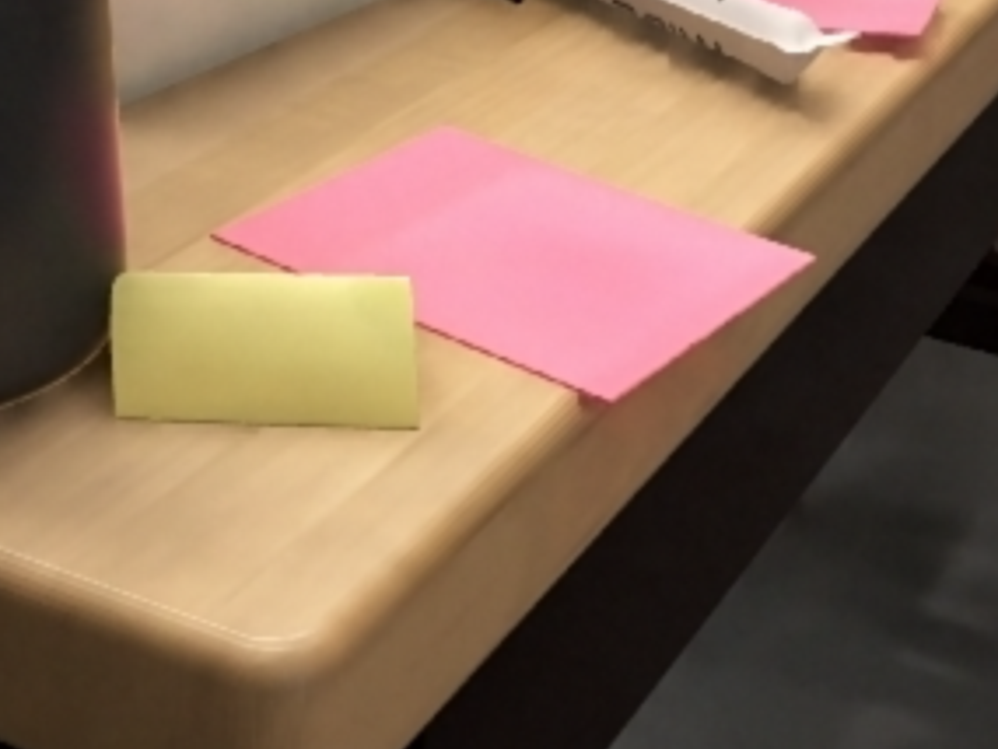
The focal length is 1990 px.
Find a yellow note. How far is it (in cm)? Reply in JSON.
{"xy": [267, 355], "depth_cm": 35.4}
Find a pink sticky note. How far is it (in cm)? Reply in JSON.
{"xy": [488, 222], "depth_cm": 42.7}
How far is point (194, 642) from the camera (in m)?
0.300
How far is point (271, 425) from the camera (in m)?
0.351
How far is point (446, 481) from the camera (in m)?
0.339
